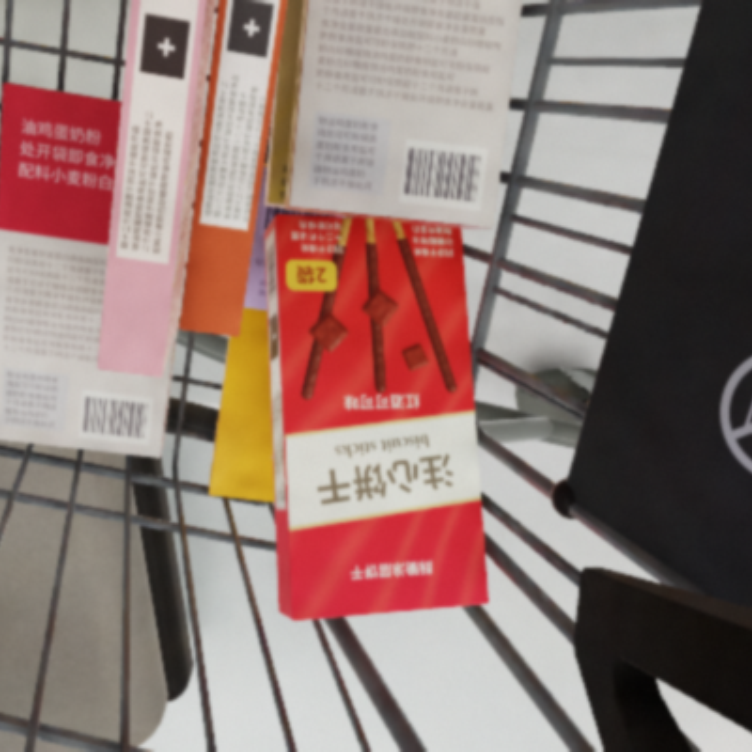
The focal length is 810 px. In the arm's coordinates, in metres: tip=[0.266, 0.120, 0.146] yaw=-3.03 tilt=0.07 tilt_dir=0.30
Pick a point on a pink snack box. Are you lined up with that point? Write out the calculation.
Pink snack box: pixel (173, 94)
Spot straight below the gripper: (328, 309)
Offset right in the picture ≈ -0.048 m
Offset up in the picture ≈ 0.079 m
Picture right, in the arm's axes = (cos(yaw), sin(yaw)) = (cos(-3.03), sin(-3.03)) = (-0.994, -0.111)
Picture up, in the arm's axes = (-sin(yaw), cos(yaw)) = (0.111, -0.994)
Move = offset right × picture right + offset up × picture up = -0.048 × (-0.994, -0.111) + 0.079 × (0.111, -0.994) = (0.056, -0.073) m
Target = tip + move = (0.266, 0.120) + (0.056, -0.073) = (0.322, 0.047) m
Distance to move = √(0.056² + (-0.073)²) = 0.092 m
Lined up (within 0.02 m)? 0.092 ≥ 0.02, so no
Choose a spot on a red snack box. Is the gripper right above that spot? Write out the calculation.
Red snack box: pixel (358, 318)
Spot straight below the gripper: (328, 309)
Offset right in the picture ≈ 0.012 m
Offset up in the picture ≈ -0.003 m
Picture right, in the arm's axes = (cos(yaw), sin(yaw)) = (cos(-3.03), sin(-3.03)) = (-0.994, -0.111)
Picture up, in the arm's axes = (-sin(yaw), cos(yaw)) = (0.111, -0.994)
Move = offset right × picture right + offset up × picture up = 0.012 × (-0.994, -0.111) + (-0.003) × (0.111, -0.994) = (-0.012, 0.002) m
Target = tip + move = (0.266, 0.120) + (-0.012, 0.002) = (0.254, 0.122) m
Distance to move = √((-0.012)² + 0.002²) = 0.012 m
Lined up (within 0.02 m)? 0.012 < 0.02, so yes
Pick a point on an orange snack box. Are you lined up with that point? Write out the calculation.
Orange snack box: pixel (228, 164)
Spot straight below the gripper: (328, 309)
Offset right in the picture ≈ -0.035 m
Offset up in the picture ≈ 0.056 m
Picture right, in the arm's axes = (cos(yaw), sin(yaw)) = (cos(-3.03), sin(-3.03)) = (-0.994, -0.111)
Picture up, in the arm's axes = (-sin(yaw), cos(yaw)) = (0.111, -0.994)
Move = offset right × picture right + offset up × picture up = -0.035 × (-0.994, -0.111) + 0.056 × (0.111, -0.994) = (0.041, -0.052) m
Target = tip + move = (0.266, 0.120) + (0.041, -0.052) = (0.307, 0.068) m
Distance to move = √(0.041² + (-0.052)²) = 0.066 m
Lined up (within 0.02 m)? 0.066 ≥ 0.02, so no
